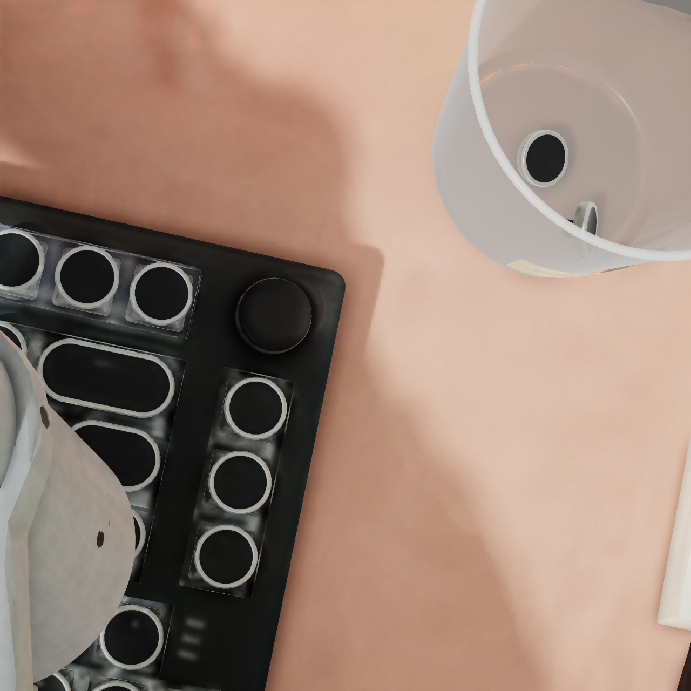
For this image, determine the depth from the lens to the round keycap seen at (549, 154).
about 19.9 inches
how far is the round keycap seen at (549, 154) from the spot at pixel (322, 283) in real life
about 3.3 inches
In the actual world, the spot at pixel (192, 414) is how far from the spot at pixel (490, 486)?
about 3.6 inches
